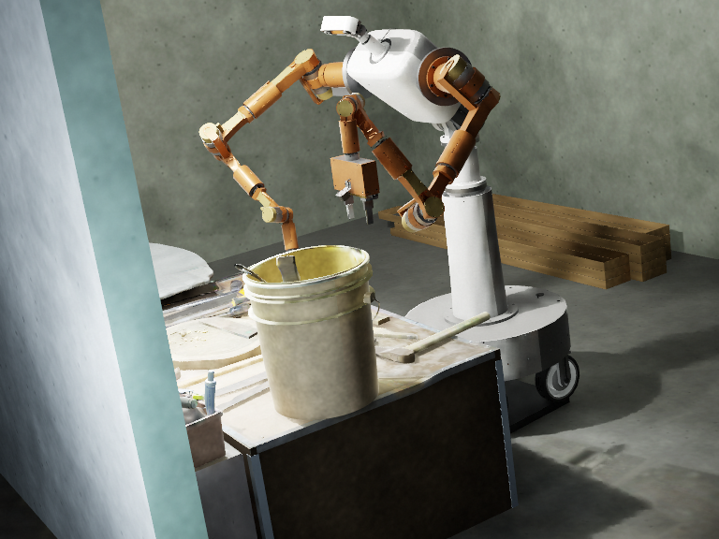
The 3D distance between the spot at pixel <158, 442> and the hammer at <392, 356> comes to 0.85 metres.
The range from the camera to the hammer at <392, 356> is 3.15 metres.
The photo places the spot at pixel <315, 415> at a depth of 2.85 metres.
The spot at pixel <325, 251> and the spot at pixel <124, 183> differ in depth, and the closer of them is the spot at pixel <124, 183>.
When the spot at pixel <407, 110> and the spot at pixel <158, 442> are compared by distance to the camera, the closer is the spot at pixel <158, 442>.
